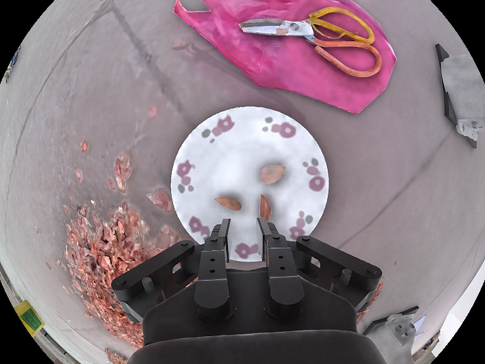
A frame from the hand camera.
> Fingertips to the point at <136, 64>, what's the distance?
Straight-line range from the fingertips to the point at <136, 64>: 23 cm.
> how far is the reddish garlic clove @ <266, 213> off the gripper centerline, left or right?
Measured sideways from the fingers, the position of the reddish garlic clove @ <266, 213> is 2 cm right.
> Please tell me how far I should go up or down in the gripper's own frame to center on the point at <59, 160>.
The gripper's vertical error to the point at <59, 160>, expressed in its own frame, is 7 cm up.
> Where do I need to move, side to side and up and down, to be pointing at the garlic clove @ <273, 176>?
The alignment correction needed for the garlic clove @ <273, 176> in the end effector's frame is 3 cm right and 4 cm up.
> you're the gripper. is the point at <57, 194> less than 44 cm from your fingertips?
Yes
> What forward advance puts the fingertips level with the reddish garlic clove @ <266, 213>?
Moving straight along its axis, the tool tip reaches the level of the reddish garlic clove @ <266, 213> after 3 cm.
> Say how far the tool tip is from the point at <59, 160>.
Distance from the fingertips to the point at <59, 160>: 32 cm.
